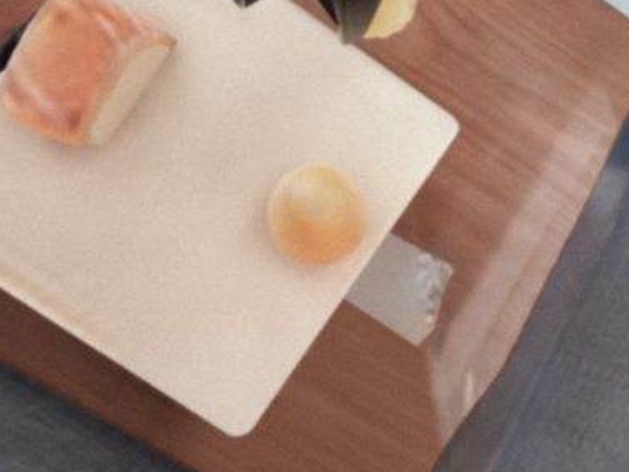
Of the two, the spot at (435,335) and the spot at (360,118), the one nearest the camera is the spot at (360,118).
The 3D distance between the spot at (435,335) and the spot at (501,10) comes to 21.8 cm.
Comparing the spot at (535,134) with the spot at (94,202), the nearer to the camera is the spot at (94,202).
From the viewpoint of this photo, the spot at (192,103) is 19.3 cm away.
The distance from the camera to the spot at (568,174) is 28.3 cm.
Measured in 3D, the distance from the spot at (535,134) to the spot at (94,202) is 24.3 cm.
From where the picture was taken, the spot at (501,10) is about 29.8 cm away.
